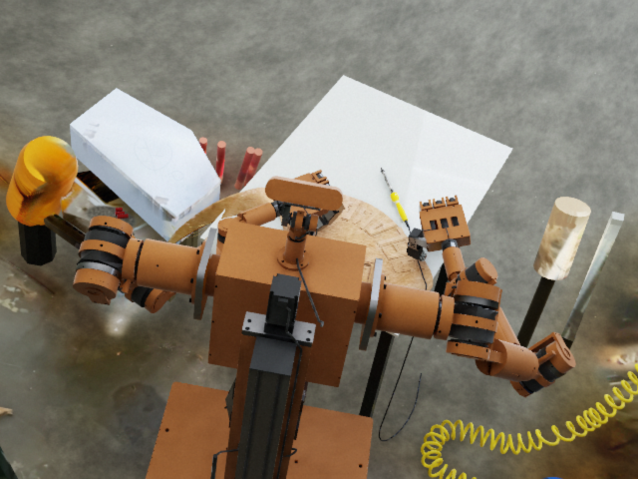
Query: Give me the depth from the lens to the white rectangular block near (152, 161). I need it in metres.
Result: About 3.29 meters.
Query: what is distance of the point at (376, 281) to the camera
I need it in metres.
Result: About 2.24 meters.
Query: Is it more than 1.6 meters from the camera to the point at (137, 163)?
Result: Yes.
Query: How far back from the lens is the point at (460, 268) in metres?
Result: About 2.74 meters.
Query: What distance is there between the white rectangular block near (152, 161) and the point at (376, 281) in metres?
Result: About 1.27 meters.
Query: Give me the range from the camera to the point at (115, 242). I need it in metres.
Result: About 2.27 meters.
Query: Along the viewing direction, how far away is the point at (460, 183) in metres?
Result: About 3.24 meters.
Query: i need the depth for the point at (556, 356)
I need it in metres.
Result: About 2.48 meters.
